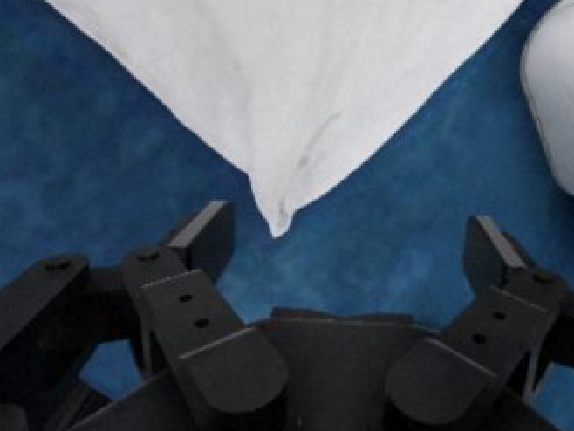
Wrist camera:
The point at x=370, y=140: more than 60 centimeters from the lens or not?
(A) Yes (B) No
(B)

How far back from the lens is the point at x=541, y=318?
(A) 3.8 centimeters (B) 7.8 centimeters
(B)

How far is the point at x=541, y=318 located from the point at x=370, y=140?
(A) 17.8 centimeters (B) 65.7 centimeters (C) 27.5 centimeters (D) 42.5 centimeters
(A)

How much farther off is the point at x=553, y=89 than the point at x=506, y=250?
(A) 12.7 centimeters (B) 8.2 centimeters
(B)

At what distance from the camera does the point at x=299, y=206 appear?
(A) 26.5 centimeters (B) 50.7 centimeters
(A)

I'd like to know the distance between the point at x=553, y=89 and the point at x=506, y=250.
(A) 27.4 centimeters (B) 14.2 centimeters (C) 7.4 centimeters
(B)

